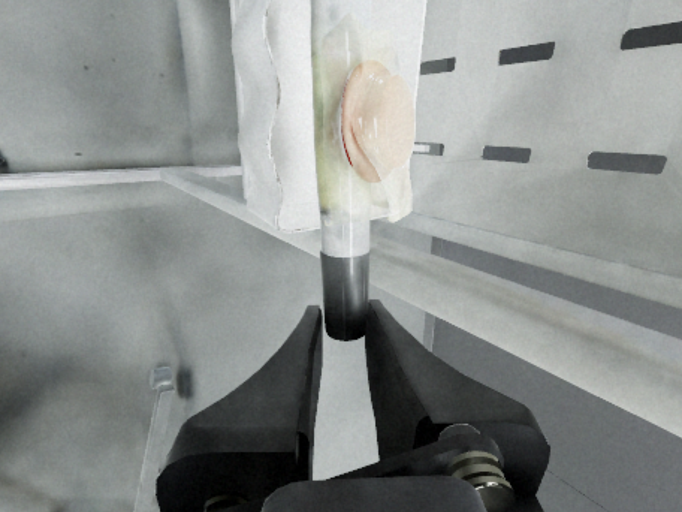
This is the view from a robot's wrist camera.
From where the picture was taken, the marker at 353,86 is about 3 in away.
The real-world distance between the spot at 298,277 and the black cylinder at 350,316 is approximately 34 in.
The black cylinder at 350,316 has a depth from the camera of 4 in.
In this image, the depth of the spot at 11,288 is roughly 21 in.
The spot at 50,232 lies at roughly 22 in from the camera.
